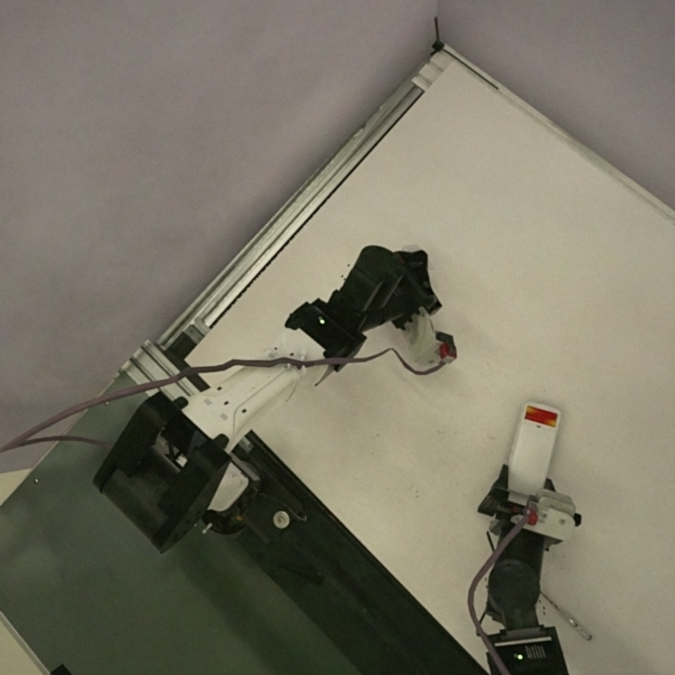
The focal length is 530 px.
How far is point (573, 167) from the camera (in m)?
0.871
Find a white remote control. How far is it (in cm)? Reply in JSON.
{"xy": [532, 455], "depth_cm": 77.8}
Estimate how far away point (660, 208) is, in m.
0.862
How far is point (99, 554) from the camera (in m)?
0.915
